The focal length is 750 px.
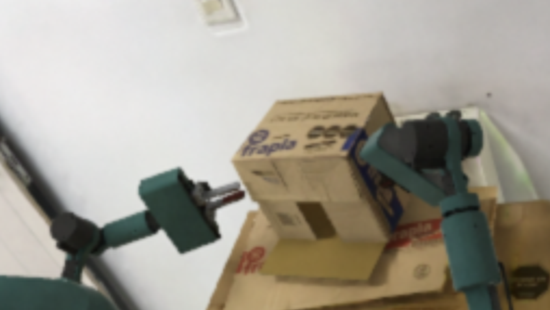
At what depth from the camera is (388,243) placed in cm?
127.0

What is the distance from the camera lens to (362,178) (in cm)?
119.4

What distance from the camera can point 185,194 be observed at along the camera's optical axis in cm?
129.6

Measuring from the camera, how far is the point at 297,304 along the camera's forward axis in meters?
1.266

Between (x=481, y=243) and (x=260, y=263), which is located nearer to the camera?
(x=481, y=243)

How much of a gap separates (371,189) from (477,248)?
359 millimetres

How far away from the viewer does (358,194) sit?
3.918 ft

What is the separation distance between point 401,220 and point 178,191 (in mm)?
388

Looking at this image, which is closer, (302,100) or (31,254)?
(302,100)

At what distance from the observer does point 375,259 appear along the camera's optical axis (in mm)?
1227

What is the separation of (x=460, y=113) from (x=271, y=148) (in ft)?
1.285

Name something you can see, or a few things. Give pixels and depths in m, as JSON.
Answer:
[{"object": "brown cardboard box", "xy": [338, 204], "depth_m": 1.239}]

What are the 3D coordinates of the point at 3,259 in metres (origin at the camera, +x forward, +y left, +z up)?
(2.117, 0.728, -0.284)

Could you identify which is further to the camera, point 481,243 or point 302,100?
point 302,100

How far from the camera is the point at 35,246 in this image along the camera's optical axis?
204.1cm

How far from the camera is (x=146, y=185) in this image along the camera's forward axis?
1.305 meters

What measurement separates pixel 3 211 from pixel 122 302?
0.414 m

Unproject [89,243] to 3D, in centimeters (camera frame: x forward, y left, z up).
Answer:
(133.4, 31.6, -15.5)
